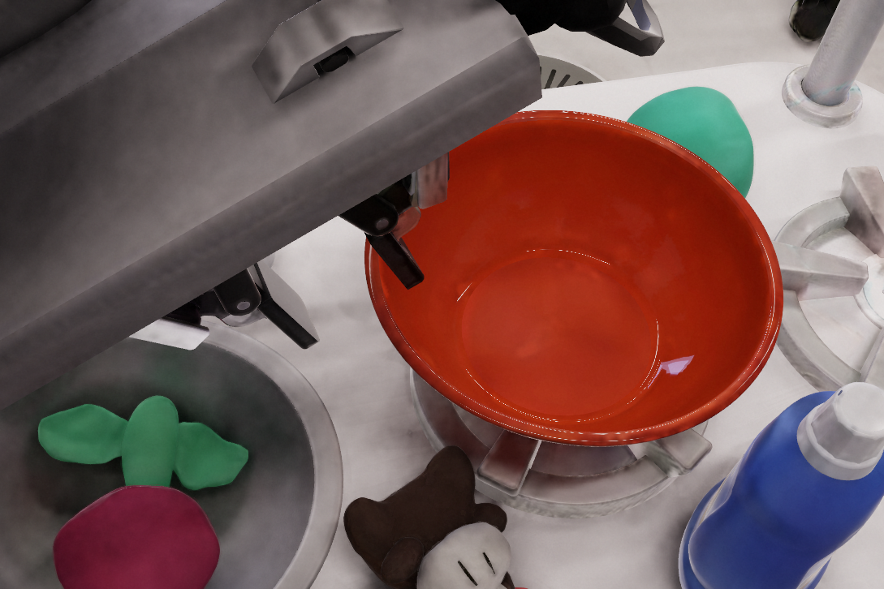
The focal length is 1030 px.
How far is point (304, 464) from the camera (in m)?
0.44
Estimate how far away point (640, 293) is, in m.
0.45
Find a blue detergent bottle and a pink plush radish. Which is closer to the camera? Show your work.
Blue detergent bottle: at (742, 532), depth ≈ 34.3 cm
Pink plush radish: at (147, 565), depth ≈ 40.1 cm
Compare the depths: 34.3 < 40.1
Answer: blue detergent bottle
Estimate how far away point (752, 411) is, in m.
0.45
